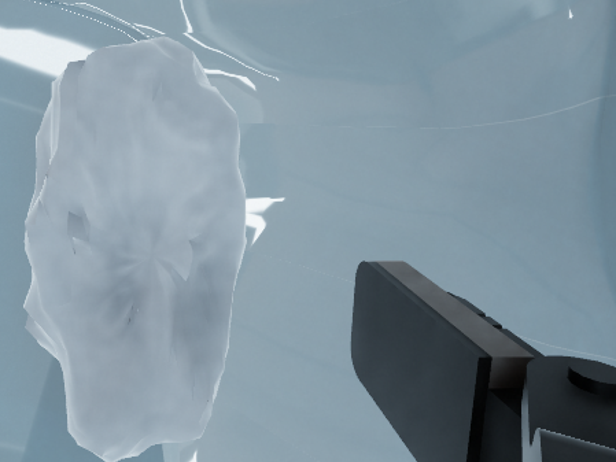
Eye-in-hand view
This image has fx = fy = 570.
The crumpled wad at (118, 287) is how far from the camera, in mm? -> 112 millimetres
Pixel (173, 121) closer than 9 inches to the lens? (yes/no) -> yes
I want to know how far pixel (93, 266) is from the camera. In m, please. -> 0.11 metres
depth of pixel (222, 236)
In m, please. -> 0.12 metres
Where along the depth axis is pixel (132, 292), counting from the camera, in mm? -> 113 millimetres
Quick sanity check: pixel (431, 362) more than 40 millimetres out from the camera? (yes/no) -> yes
